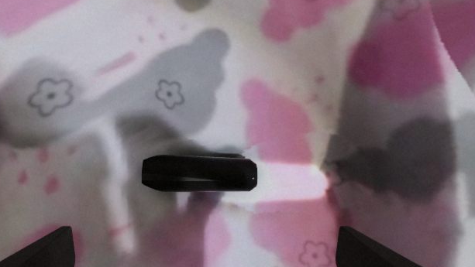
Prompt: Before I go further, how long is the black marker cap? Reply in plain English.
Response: I'd put the black marker cap at 0.050m.

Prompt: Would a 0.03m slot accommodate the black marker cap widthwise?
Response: Yes.

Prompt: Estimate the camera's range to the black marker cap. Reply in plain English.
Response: I'd say 0.158m.

